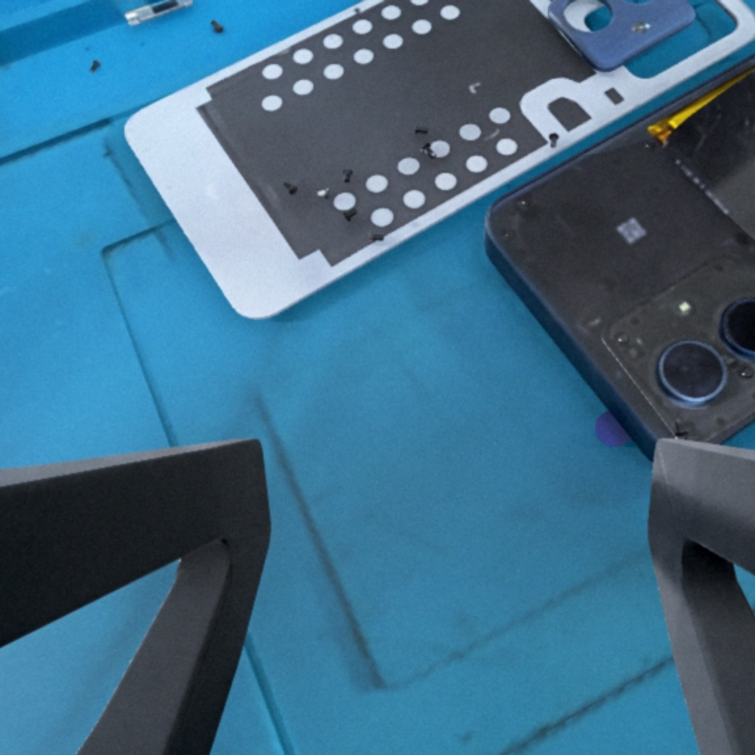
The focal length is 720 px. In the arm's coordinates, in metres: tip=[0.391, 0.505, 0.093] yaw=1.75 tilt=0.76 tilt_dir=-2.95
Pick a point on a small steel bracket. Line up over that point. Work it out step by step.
Small steel bracket: pixel (155, 8)
Going straight down, the gripper lands at: (467, 558)
Gap right in the image ≈ -0.089 m
Gap up in the image ≈ 0.152 m
Image right, in the arm's axes = (cos(yaw), sin(yaw)) = (cos(1.75), sin(1.75)) = (-0.178, 0.984)
Image up, in the arm's axes = (-sin(yaw), cos(yaw)) = (-0.984, -0.178)
Move = gap right · image right + gap up · image up = -0.089 · (-0.178, 0.984) + 0.152 · (-0.984, -0.178) = (-0.134, -0.115) m
Goal = tip + move = (0.391, 0.505) + (-0.134, -0.115) = (0.257, 0.390) m
Length of the move = √((-0.134)² + (-0.115)²) = 0.177 m
Already lined up (within 0.02 m)? 0.177 ≥ 0.02, so no
